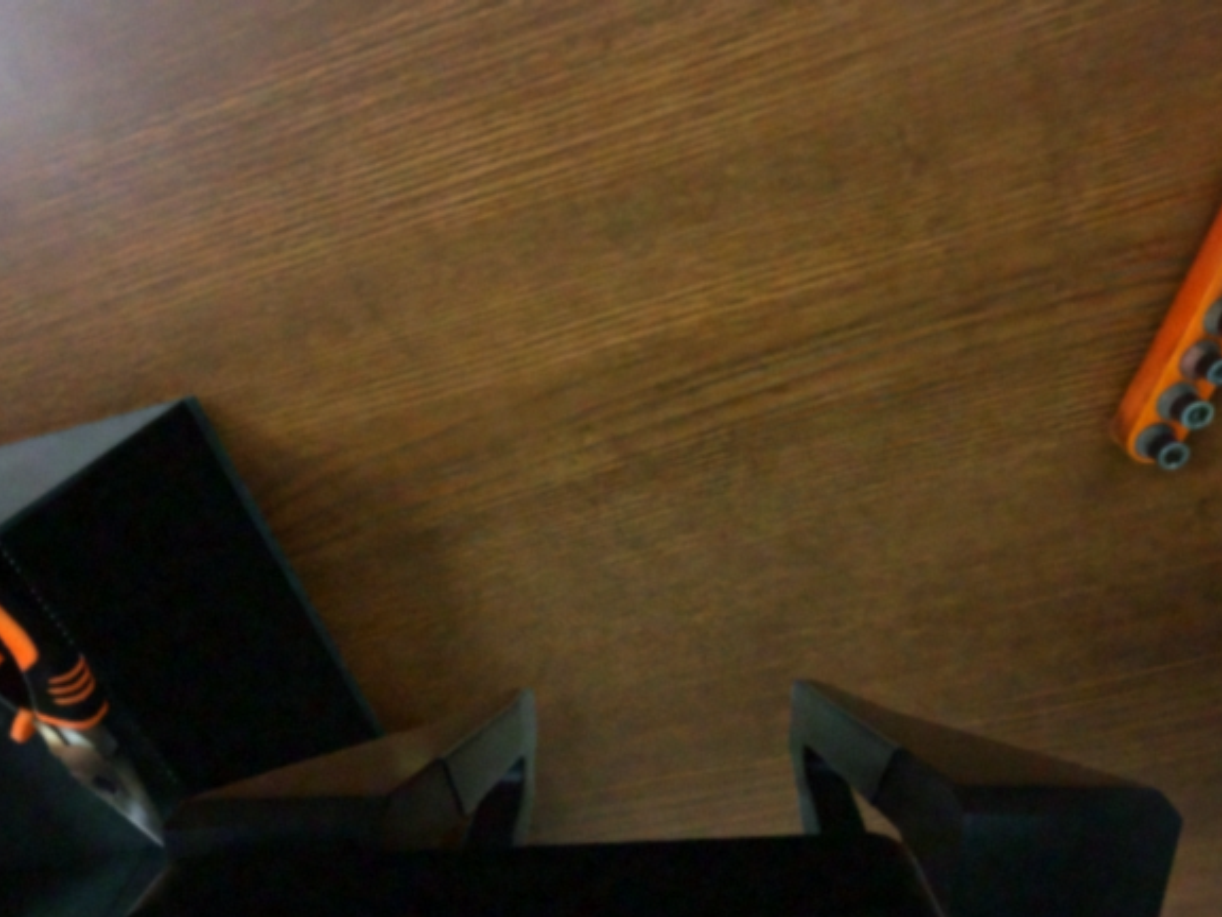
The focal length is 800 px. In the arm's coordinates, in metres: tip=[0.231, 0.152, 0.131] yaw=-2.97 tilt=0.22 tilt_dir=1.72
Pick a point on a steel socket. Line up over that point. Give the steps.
Steel socket: pixel (1203, 353)
Going straight down, the gripper lands at: (663, 457)
Offset right in the image ≈ 0.148 m
Offset up in the image ≈ 0.040 m
Image right, in the arm's axes = (cos(yaw), sin(yaw)) = (cos(-2.97), sin(-2.97)) = (-0.985, -0.171)
Image up, in the arm's axes = (-sin(yaw), cos(yaw)) = (0.171, -0.985)
Move = offset right × image right + offset up × image up = 0.148 × (-0.985, -0.171) + 0.040 × (0.171, -0.985) = (-0.139, -0.065) m
Target = tip + move = (0.231, 0.152) + (-0.139, -0.065) = (0.092, 0.087) m
Distance to move = √((-0.139)² + (-0.065)²) = 0.153 m
Lined up before moving (within 0.02 m)? 0.153 ≥ 0.02, so no
